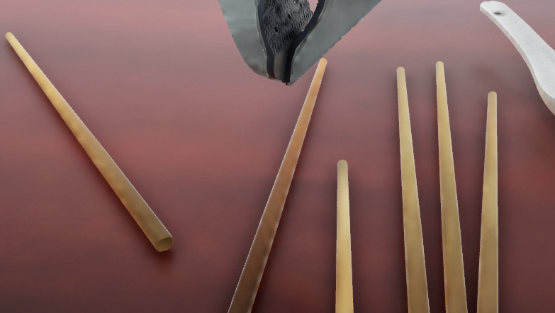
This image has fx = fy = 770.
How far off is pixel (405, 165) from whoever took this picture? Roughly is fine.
Pixel (405, 165) sits about 13 inches away.
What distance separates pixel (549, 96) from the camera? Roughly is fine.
Close to 15 inches.
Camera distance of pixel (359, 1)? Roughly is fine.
It's 10 inches away.
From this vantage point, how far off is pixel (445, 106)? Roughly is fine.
That's 15 inches.
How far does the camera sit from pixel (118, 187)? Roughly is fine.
The depth is 12 inches.
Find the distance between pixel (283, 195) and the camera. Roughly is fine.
Depth: 12 inches.
